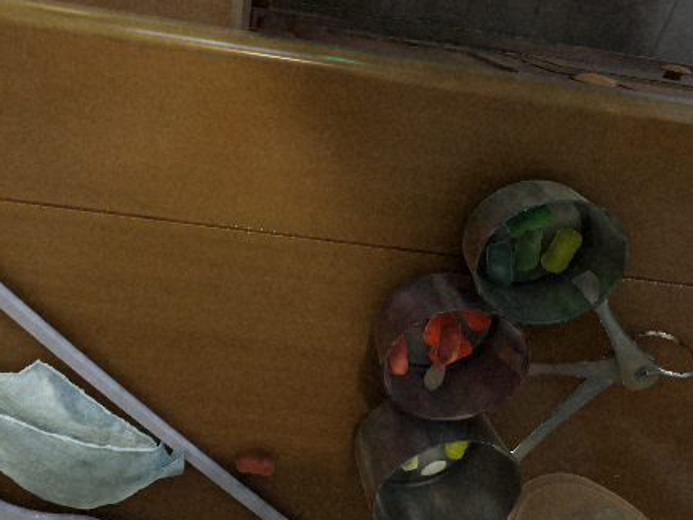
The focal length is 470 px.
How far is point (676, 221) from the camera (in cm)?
23.2
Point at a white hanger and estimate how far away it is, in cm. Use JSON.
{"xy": [12, 514], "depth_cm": 30.3}
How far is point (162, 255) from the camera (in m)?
0.236
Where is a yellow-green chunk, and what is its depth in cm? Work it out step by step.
Pixel: (557, 261)
Edge pixels: (549, 270), (574, 230)
Apparent span = √((574 - 549)² + (270 - 230)²) = 47 px
Physical span ≈ 2.2 cm
Distance = focal length × physical span / apparent span = 470 × 2.2 / 47 = 22.0 cm
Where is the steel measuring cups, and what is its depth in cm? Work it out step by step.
Pixel: (549, 296)
Edge pixels: (358, 466), (628, 255)
Apparent span = √((628 - 358)² + (466 - 255)²) = 343 px
Physical span ≈ 17.1 cm
Distance = focal length × physical span / apparent span = 470 × 17.1 / 343 = 23.4 cm
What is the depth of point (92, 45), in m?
0.194
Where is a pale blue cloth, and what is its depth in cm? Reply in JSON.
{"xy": [48, 460], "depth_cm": 25.8}
